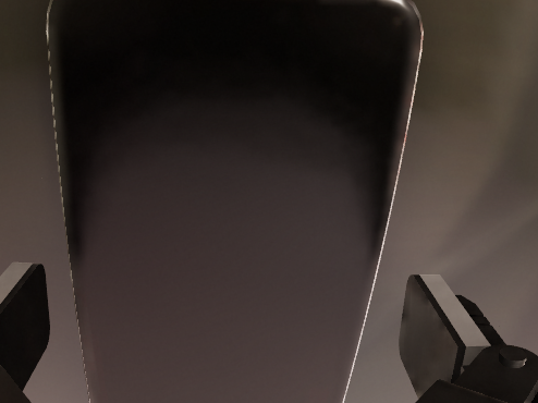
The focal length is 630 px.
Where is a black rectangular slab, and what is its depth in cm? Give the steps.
Location: (212, 275)
Opposite edges: (61, 197), (391, 208)
Size in the image = √((391 - 61)² + (208 - 197)²) = 330 px
True size ≈ 7.7 cm
Distance from the camera = focal length × true size / size in the image = 630 × 7.7 / 330 = 14.7 cm
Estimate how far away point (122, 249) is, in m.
0.151
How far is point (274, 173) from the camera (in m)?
0.139
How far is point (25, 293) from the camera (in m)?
0.130
